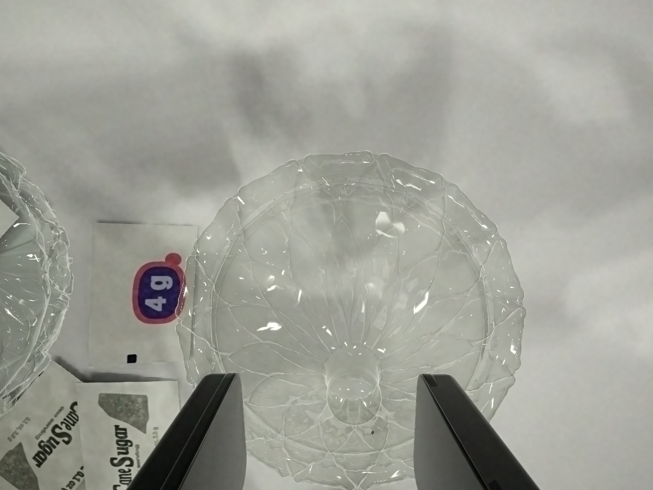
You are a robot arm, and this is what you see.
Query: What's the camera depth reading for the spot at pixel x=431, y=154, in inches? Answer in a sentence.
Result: It's 4.9 inches away.
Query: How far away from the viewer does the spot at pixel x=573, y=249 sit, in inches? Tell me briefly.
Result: Roughly 5.0 inches from the viewpoint.
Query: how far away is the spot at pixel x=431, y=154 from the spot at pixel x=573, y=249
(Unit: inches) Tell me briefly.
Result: Somewhere around 2.5 inches.
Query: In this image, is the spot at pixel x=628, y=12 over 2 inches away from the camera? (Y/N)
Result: Y
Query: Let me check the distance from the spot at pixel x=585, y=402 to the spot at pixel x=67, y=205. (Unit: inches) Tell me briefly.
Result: Around 8.5 inches, point to point.
